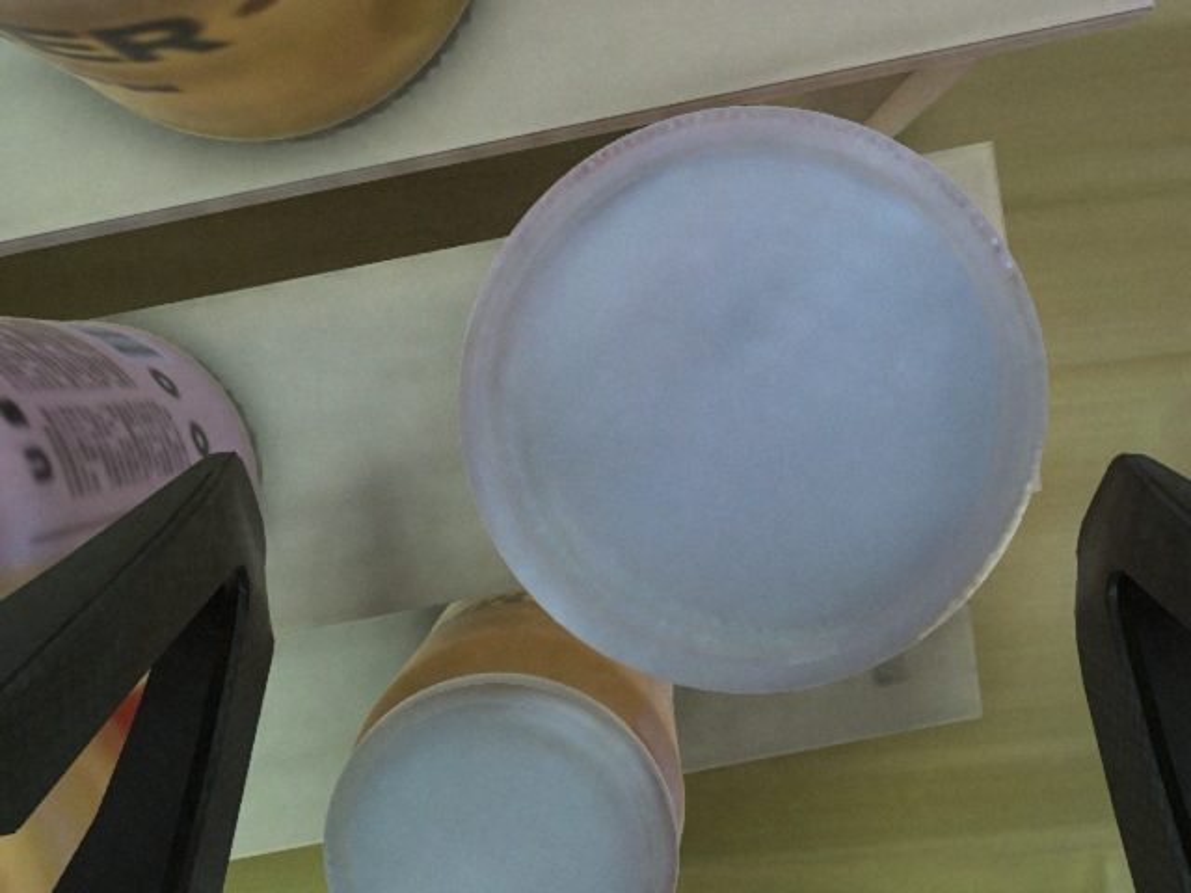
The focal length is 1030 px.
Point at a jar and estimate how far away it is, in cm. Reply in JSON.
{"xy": [808, 495], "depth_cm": 10.6}
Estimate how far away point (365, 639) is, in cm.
26.5
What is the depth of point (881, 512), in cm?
10.6
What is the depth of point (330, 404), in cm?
20.0
